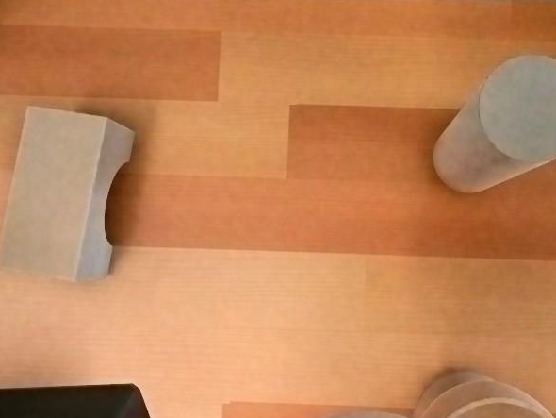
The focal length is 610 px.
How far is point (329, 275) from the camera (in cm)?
24.3
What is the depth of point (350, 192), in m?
0.246
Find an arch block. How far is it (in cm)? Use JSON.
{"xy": [71, 190], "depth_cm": 21.6}
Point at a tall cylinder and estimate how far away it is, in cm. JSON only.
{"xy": [535, 103], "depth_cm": 15.8}
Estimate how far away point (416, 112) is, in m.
0.249
